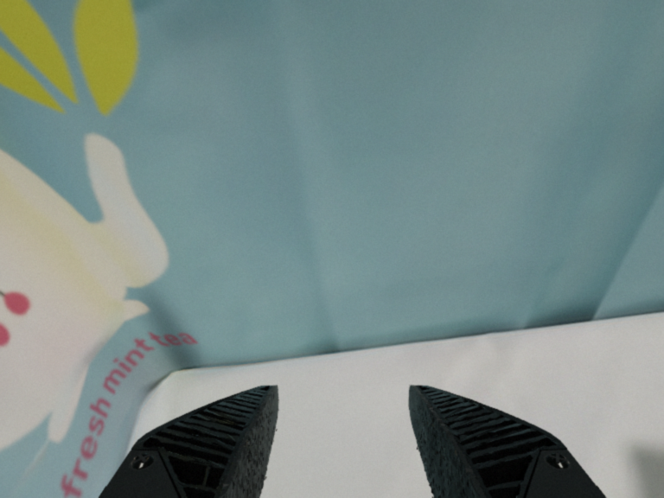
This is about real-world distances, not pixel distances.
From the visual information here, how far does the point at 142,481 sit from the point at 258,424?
0.107 ft

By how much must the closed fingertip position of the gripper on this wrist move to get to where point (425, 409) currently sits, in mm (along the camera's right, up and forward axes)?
(24, 4, -26)

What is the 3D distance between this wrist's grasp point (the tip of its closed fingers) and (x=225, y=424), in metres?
0.05

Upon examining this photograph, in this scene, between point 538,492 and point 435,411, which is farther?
point 435,411

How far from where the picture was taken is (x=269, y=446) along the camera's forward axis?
0.13 metres

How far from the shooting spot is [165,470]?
9.5 centimetres

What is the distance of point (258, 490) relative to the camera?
11.9 centimetres

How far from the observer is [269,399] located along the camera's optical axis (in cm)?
13.3

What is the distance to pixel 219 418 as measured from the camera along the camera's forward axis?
4.70 inches

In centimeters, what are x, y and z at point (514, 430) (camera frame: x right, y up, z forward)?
(4.6, -4.6, 11.0)

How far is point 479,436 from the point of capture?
4.24 inches

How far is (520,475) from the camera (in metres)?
0.10

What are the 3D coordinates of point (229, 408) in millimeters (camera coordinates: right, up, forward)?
(-29, -45, 124)

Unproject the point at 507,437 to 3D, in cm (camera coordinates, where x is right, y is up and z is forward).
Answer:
(4.3, -4.6, 10.7)

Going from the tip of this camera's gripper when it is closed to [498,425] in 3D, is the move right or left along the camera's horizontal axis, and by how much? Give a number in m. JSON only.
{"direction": "right", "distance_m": 0.040}

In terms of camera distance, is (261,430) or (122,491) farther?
(261,430)

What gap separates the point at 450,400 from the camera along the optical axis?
0.432 ft

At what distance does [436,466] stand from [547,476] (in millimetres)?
32

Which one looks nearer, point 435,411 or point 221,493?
point 221,493

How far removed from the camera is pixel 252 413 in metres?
0.12

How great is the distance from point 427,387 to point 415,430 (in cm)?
1.4

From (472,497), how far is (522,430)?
0.091 feet
